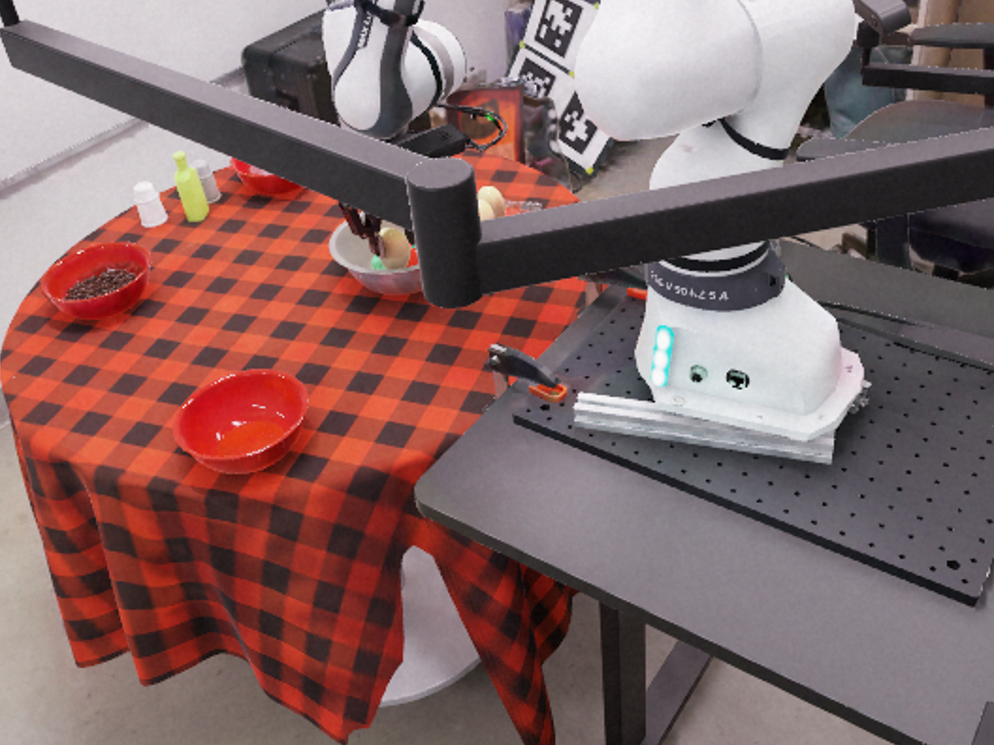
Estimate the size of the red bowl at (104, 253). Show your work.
Physical size ≈ 16.2 cm
Opposite edges: (41, 281), (148, 281)
Size in the image = 148 - 41 = 107 px
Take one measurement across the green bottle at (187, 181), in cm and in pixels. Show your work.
Physical size ≈ 12.4 cm
Opposite edges: (177, 152), (201, 221)
Size in the image = √((201 - 177)² + (221 - 152)²) = 73 px
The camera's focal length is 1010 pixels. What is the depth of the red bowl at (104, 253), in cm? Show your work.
Depth = focal length · physical size / size in the image = 1010 · 16.2 / 107 = 152.9 cm
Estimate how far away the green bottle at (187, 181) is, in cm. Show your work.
Depth = focal length · physical size / size in the image = 1010 · 12.4 / 73 = 171.6 cm
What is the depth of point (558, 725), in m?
1.71
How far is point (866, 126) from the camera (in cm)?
230.3
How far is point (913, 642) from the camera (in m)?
0.81
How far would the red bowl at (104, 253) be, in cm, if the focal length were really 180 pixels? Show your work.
Depth = focal length · physical size / size in the image = 180 · 16.2 / 107 = 27.3 cm
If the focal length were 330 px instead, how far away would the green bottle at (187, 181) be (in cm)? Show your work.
Depth = focal length · physical size / size in the image = 330 · 12.4 / 73 = 56.1 cm
